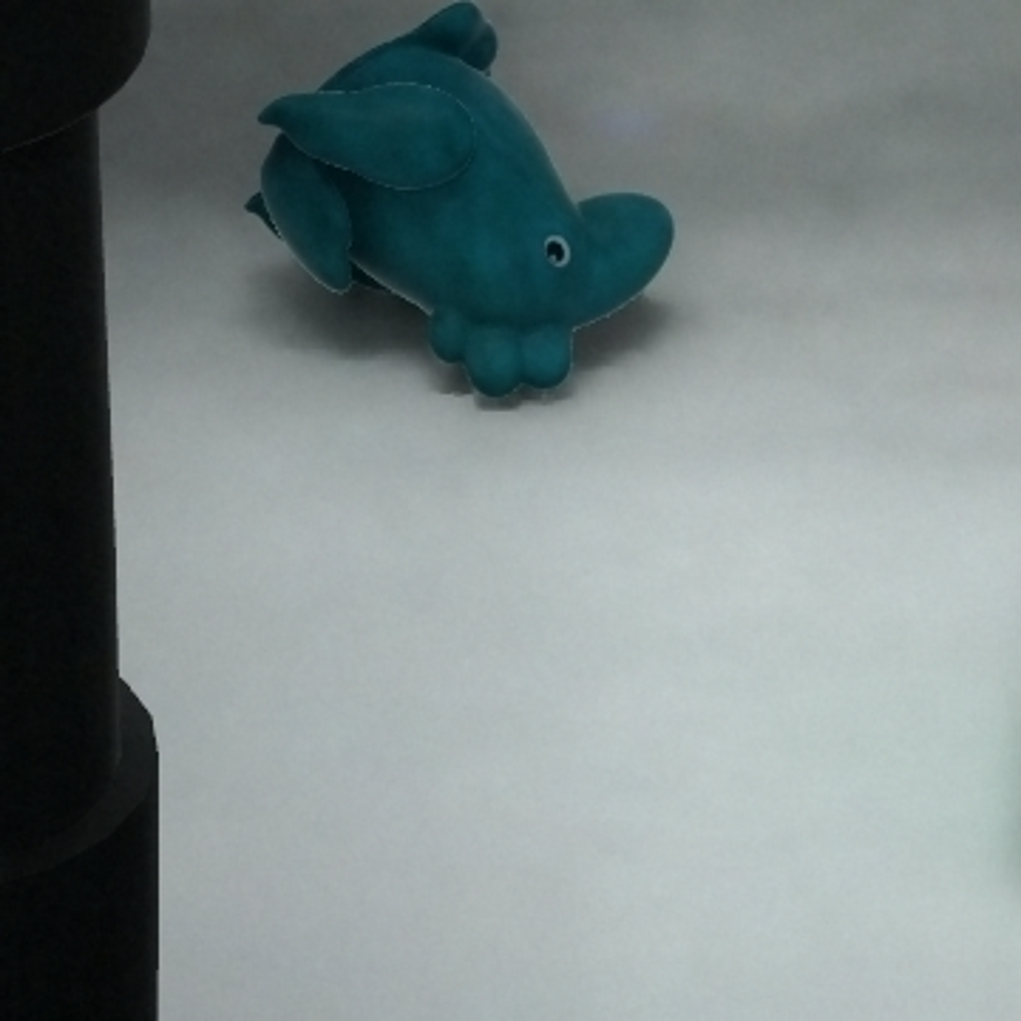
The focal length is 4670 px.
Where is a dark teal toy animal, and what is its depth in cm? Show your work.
Position in the image: (460, 163)
Edge pixels: (330, 76), (581, 327)
Size in pixels = √((581 - 330)² + (327 - 76)²) = 355 px
Actual size ≈ 6.9 cm
Distance from the camera = focal length × actual size / size in pixels = 4670 × 6.9 / 355 = 90.8 cm
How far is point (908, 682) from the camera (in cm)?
83.4
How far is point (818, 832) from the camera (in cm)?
79.5
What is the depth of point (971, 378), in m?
0.92
